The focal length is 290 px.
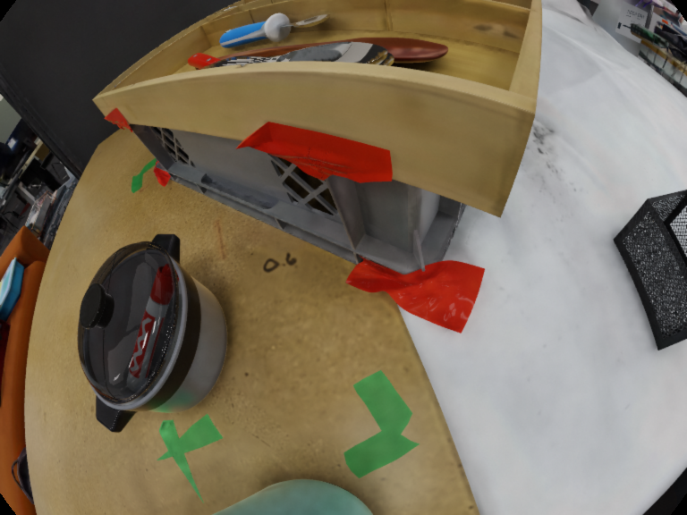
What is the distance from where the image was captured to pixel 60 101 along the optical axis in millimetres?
411

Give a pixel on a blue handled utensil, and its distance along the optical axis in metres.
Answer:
(253, 32), 0.200 metres

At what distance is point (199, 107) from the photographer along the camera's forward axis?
0.426 feet

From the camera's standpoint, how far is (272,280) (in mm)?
228

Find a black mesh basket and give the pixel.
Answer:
(623, 236)

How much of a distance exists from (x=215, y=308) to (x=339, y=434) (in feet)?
0.421

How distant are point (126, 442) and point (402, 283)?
28.7cm

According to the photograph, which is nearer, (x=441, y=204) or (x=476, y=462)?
(x=476, y=462)

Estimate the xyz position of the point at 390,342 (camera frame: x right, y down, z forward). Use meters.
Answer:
(0.032, 0.058, 0.187)

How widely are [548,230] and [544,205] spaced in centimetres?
2.8

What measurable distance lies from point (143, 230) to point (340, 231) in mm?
265

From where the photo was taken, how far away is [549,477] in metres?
0.108

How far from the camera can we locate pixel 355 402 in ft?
0.561

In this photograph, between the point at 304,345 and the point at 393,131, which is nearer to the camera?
the point at 393,131

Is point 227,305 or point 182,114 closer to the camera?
point 182,114

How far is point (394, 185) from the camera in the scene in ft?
0.462

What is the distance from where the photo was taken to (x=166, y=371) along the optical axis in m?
0.139

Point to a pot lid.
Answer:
(119,367)

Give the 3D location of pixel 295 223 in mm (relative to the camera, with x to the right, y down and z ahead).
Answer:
(-37, -26, 221)

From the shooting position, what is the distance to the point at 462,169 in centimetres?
8.1
